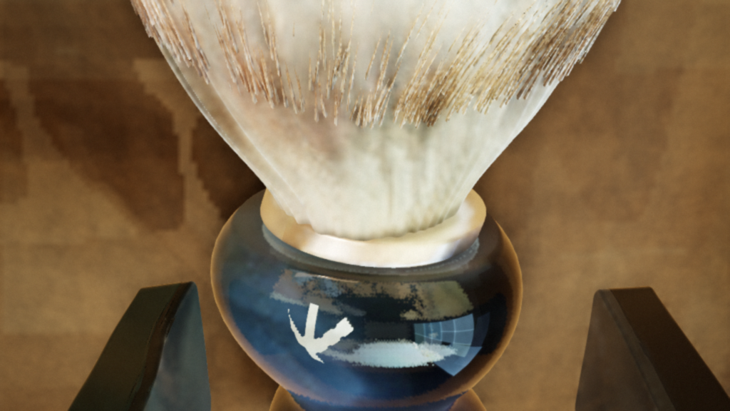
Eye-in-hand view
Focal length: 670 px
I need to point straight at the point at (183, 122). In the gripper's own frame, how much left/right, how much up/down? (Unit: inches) Left: 1.2 inches; up: 0.8 inches
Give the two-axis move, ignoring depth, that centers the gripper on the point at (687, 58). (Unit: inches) Right: 1.7 inches; up: 1.2 inches
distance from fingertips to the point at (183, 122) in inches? Around 1.8 inches
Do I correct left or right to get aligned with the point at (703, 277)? Right
